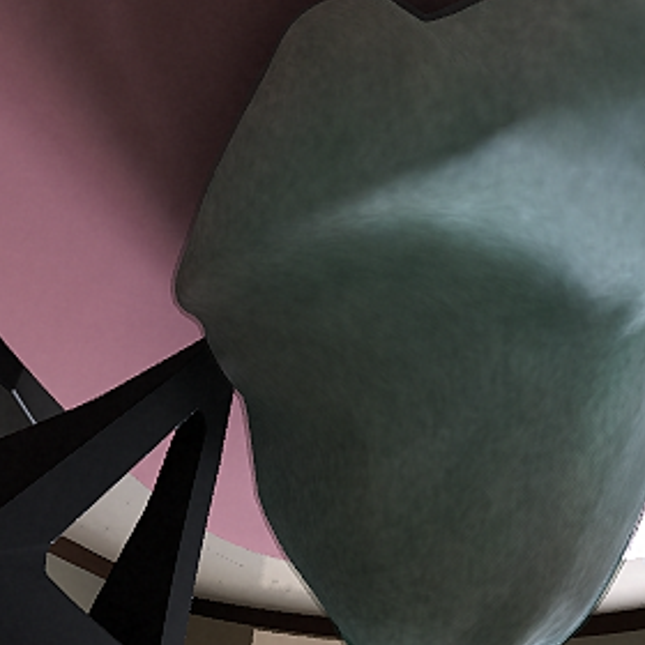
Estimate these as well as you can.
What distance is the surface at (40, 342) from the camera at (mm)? 173 millimetres
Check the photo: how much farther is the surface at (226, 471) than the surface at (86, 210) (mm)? 104 millimetres
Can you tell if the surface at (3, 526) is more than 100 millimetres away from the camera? No
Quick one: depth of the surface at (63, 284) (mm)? 143 millimetres
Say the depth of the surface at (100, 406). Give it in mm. 87 millimetres
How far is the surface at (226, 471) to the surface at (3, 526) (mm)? 163 millimetres
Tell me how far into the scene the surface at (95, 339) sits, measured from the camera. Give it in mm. 161 millimetres
